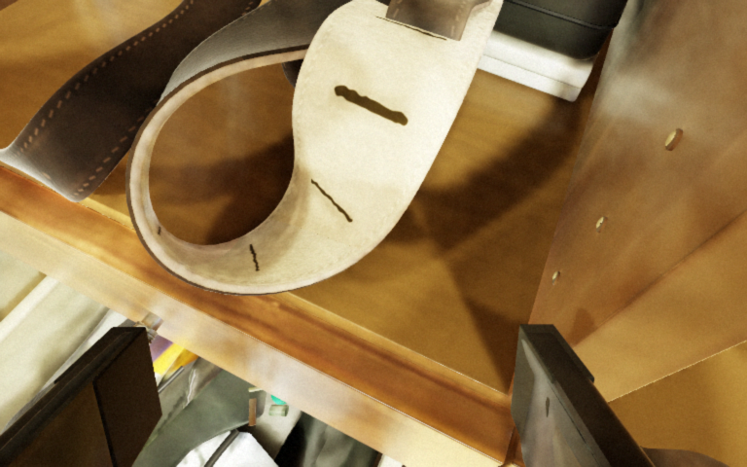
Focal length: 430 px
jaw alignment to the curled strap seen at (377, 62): Right 1cm / up 6cm.
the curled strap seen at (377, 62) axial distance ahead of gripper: 6cm.
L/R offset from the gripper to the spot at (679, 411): Right 11cm.
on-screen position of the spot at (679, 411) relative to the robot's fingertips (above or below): Below.
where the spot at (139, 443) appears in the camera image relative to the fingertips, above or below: Below.
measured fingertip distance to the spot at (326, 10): 13cm.
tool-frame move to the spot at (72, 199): Left 10cm / up 2cm / forward 7cm.
